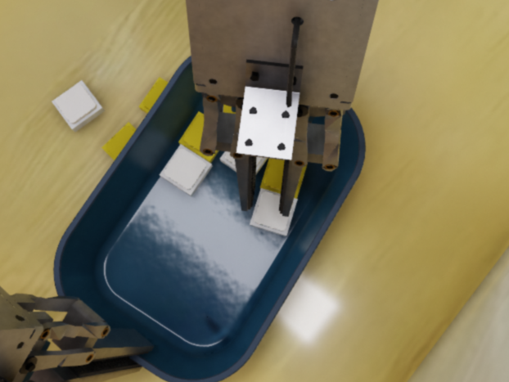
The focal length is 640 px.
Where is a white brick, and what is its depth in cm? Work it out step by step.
Position in the image: (192, 171)
Endpoints: (169, 159), (201, 180)
Apparent span = sqrt((201 - 169)^2 + (180 - 159)^2) = 38 px
Real span: about 3.1 cm
Distance from the camera = focal length * real span / apparent span = 640 * 3.1 / 38 = 52.2 cm
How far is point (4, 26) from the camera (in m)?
0.570
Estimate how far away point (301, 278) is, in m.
0.517
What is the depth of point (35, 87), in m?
0.557
